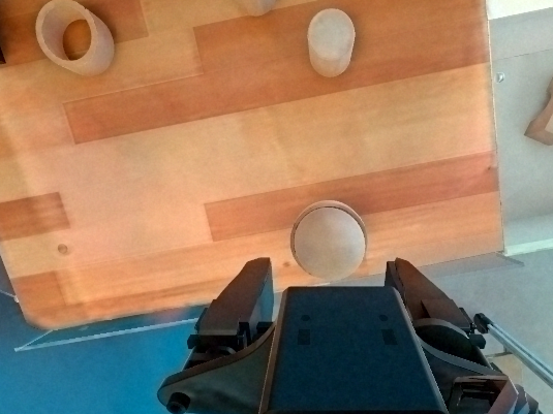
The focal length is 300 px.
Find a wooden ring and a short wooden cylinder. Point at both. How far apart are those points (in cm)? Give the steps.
Wooden ring: at (47, 31), depth ≈ 19.7 cm
Short wooden cylinder: at (328, 30), depth ≈ 17.9 cm
Offset across the image ≈ 18.6 cm
Depth offset = 19.7 − 17.9 = 1.8 cm
Distance = √(offset across the image² + depth offset²) = √(18.6² + 1.8²) = 18.7 cm
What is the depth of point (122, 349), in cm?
44.3
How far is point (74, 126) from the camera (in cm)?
22.0
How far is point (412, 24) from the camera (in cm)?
20.4
